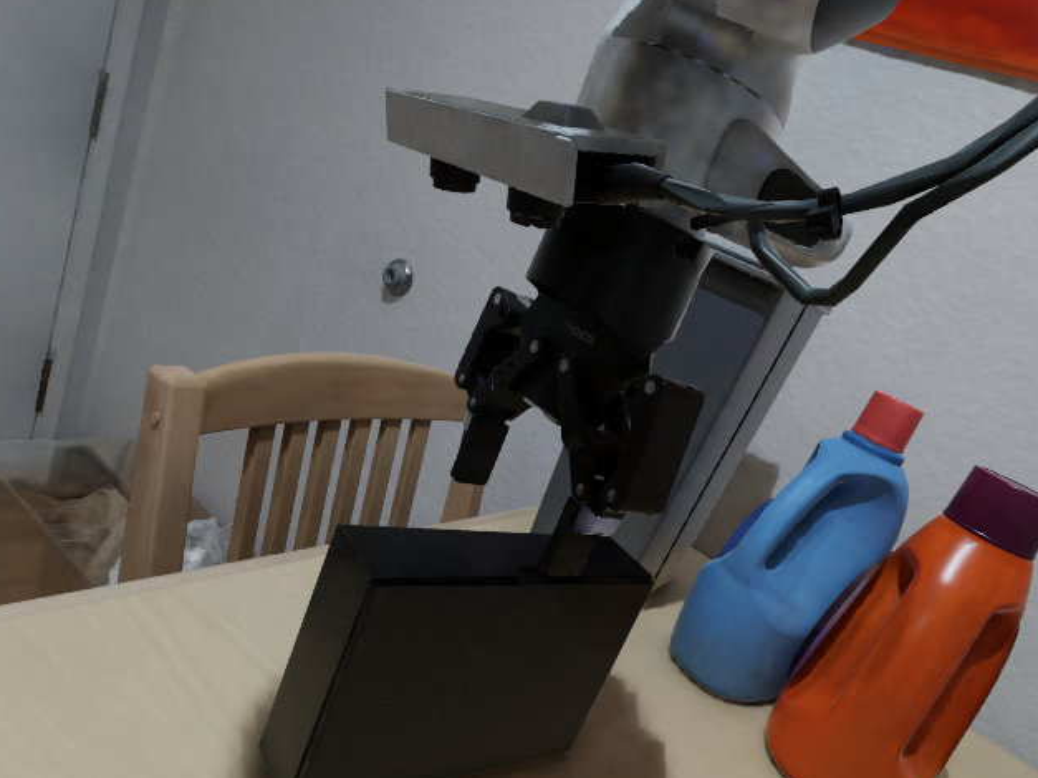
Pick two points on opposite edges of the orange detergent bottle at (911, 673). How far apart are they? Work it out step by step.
Actual size ≈ 13.7 cm
Opposite edges: (829, 620), (975, 716)
Size in pixels = √((975 − 829)² + (716 − 620)²) = 175 px
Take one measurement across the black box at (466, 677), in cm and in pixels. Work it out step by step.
Actual size ≈ 19.7 cm
Opposite edges: (284, 669), (604, 684)
Size in pixels = √((604 − 284)² + (684 − 669)²) = 320 px
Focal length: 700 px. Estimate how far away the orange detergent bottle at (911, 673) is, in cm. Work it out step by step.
Distance from the camera = focal length × actual size ÷ size in pixels = 700 × 13.7 ÷ 175 = 54.8 cm
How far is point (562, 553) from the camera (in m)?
0.317
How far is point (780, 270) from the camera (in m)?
0.200
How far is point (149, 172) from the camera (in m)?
1.590
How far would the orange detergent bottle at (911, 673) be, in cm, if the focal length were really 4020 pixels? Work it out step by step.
Distance from the camera = focal length × actual size ÷ size in pixels = 4020 × 13.7 ÷ 175 = 314.7 cm
